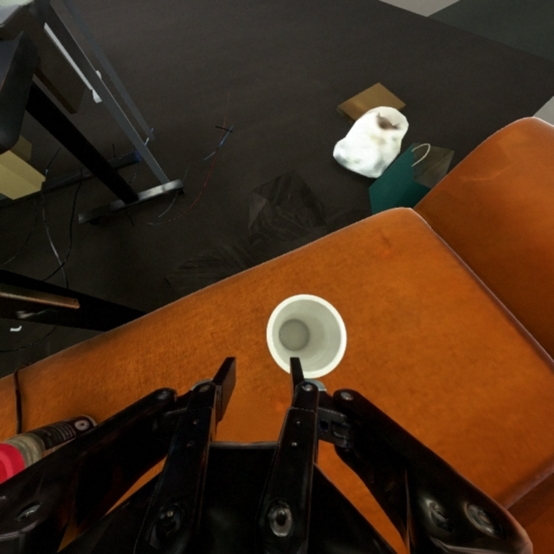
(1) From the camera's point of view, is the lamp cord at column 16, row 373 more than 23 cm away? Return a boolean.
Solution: true
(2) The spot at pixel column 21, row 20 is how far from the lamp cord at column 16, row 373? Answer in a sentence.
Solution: Between the lamp cord at column 16, row 373 and the spot at pixel column 21, row 20, the distance is 58.3 cm.
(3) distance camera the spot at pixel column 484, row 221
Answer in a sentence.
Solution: From the lens, the spot at pixel column 484, row 221 is about 36.9 cm away.
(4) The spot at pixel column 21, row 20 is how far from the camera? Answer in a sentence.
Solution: The estimated depth of the spot at pixel column 21, row 20 from the camera is 22.2 cm.
